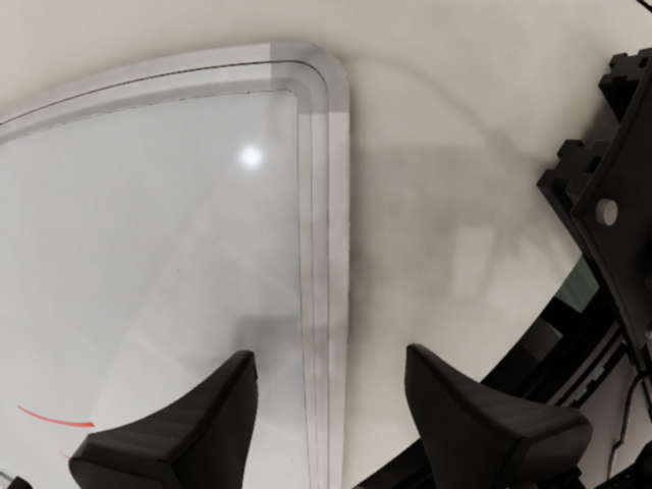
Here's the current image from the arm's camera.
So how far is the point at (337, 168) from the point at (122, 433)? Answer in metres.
0.095

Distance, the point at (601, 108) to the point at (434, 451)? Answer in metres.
0.175

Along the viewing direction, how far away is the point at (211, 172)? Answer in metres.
0.105

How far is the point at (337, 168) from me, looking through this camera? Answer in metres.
0.102

